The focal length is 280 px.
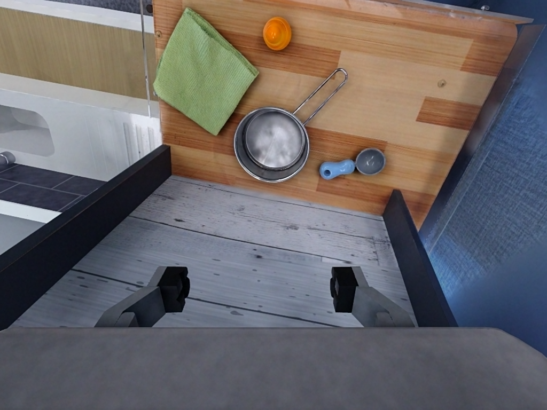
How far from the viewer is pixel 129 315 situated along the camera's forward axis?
0.389 ft

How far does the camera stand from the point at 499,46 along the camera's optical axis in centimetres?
29.8

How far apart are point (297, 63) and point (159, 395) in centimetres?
34.0

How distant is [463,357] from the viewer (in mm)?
94

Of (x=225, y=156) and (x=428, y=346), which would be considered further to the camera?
(x=225, y=156)

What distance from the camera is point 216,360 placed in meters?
0.092

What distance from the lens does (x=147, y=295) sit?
5.15 inches

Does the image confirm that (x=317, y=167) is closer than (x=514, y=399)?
No

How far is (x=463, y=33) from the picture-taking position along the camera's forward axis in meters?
0.297

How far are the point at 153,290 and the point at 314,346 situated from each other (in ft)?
0.261

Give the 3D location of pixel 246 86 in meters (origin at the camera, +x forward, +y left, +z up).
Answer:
(0.346, 0.033, 0.145)

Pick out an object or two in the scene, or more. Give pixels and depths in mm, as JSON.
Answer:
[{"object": "silver metal pan", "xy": [264, 146], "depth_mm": 388}, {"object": "grey scoop", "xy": [369, 160], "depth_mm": 376}, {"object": "green folded cloth", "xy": [204, 87], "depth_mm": 354}]

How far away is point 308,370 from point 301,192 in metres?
0.338

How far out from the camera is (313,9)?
304mm

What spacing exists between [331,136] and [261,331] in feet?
1.017

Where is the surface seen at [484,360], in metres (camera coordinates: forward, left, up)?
(0.093, -0.069, -0.051)

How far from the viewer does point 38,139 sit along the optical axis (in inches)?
19.55

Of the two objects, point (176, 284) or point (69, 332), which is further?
point (176, 284)
